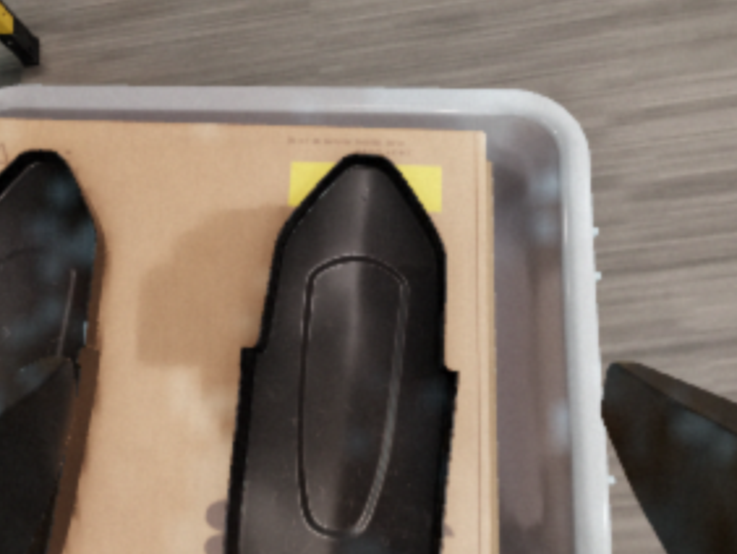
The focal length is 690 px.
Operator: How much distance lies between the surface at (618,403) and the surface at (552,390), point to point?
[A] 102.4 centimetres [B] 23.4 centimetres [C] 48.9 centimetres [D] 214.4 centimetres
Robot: C
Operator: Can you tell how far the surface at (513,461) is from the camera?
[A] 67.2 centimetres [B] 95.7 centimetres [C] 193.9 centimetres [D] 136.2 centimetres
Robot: A
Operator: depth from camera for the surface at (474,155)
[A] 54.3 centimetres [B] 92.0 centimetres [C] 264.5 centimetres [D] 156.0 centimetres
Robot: A
